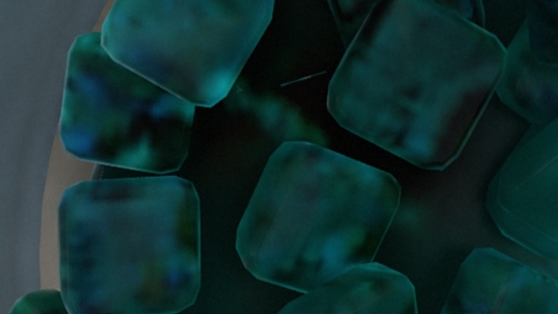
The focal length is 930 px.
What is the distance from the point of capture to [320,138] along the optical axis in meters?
0.112

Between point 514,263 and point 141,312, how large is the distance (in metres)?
0.042

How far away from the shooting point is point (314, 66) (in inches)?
4.46

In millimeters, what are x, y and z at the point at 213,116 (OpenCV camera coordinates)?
(-8, -5, 118)

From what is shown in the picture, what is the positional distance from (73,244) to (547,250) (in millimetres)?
54

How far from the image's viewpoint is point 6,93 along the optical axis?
5.65 inches

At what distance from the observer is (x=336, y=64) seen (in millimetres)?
112

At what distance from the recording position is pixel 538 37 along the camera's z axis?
3.92 inches

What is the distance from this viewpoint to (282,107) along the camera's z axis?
4.49 inches

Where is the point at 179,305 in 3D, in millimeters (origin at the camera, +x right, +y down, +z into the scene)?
(-12, 17, 109)

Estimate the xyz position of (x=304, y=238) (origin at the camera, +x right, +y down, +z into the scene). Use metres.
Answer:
(0.003, 0.009, 0.104)

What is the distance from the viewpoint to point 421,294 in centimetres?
10.9

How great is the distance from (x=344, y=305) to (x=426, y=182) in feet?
0.068

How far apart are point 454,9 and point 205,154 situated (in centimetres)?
3.6

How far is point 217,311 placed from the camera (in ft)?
0.377

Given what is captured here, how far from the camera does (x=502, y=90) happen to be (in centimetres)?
10.7
